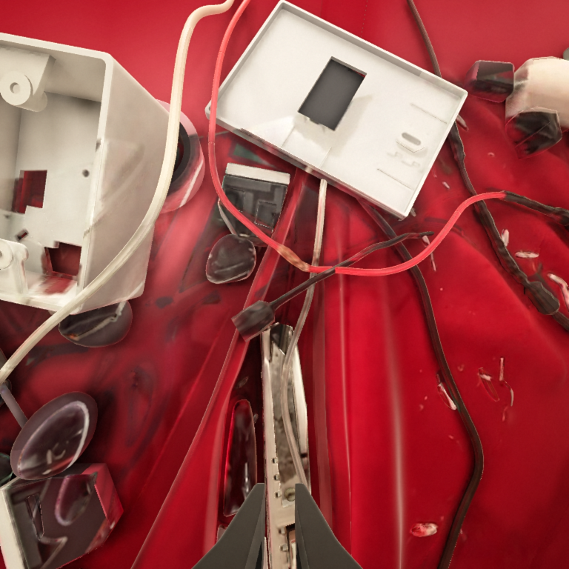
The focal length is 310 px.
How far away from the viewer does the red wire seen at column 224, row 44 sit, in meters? roughly 0.179 m
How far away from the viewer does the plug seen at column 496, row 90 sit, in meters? roughly 0.206 m
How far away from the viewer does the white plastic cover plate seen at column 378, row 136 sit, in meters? roughly 0.177 m
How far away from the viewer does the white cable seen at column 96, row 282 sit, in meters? roughly 0.113 m
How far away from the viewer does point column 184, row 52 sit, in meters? roughly 0.116 m
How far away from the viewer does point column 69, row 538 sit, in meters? roughly 0.139 m
